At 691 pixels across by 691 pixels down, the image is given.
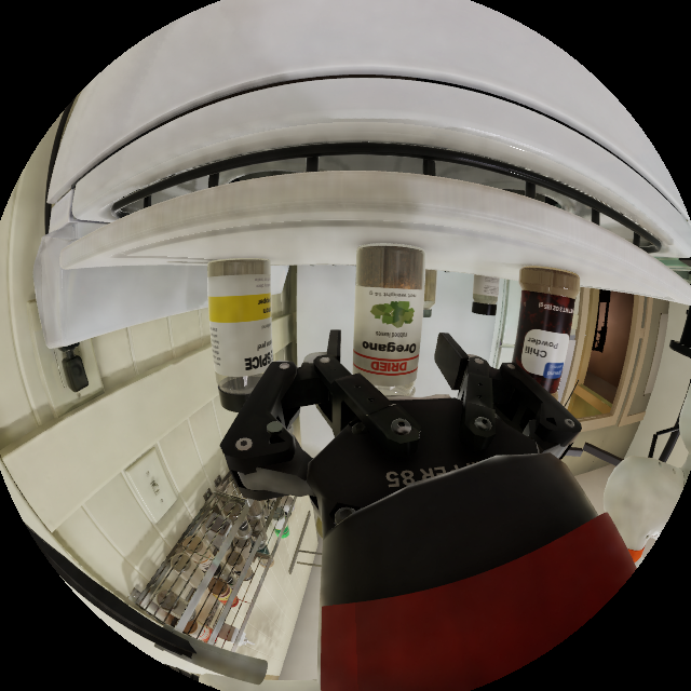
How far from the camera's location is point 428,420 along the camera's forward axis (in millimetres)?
86

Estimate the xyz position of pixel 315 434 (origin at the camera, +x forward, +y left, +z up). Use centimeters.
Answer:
(87.2, 10.7, -32.2)

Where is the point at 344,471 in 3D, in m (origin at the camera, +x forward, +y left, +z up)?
(0.066, 0.000, -0.036)

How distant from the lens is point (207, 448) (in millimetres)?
431

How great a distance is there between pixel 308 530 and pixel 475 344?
131.5cm

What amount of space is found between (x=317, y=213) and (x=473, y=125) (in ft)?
0.25

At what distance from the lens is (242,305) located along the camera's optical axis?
0.21 m

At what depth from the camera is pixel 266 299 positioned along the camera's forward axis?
23.4 cm

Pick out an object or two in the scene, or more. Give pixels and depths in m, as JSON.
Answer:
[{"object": "chili powder jar", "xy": [539, 361], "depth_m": 0.134}, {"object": "oregano jar", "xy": [381, 263], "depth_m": 0.129}, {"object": "seasoning jar", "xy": [228, 295], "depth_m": 0.208}]

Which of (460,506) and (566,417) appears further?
(566,417)

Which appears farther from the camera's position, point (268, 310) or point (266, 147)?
point (268, 310)

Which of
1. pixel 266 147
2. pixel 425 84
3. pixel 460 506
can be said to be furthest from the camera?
pixel 266 147

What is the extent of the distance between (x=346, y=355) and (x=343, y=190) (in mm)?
722

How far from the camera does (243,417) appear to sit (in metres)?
0.08

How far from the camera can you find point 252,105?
0.226ft

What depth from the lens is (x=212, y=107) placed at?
0.226 feet

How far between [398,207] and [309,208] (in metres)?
0.03

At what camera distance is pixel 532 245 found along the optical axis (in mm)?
82
